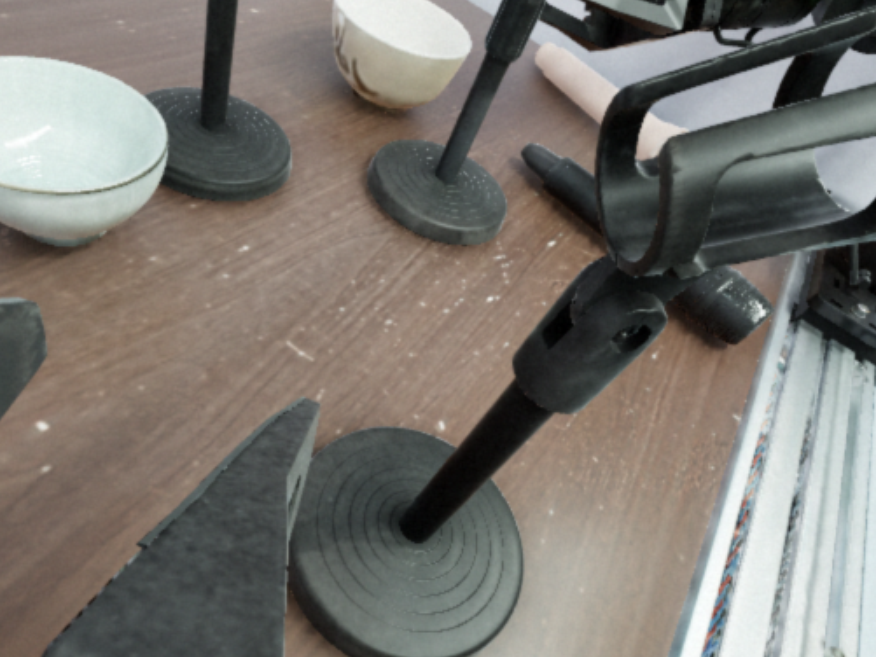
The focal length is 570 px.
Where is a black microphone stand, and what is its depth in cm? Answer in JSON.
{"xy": [404, 596], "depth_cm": 23.3}
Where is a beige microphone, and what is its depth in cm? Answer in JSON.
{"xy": [577, 86], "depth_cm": 60.2}
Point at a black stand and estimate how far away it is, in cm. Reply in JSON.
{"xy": [476, 212], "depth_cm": 41.5}
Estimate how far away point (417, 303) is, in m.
0.366
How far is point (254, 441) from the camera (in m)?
0.087
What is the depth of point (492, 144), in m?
0.519
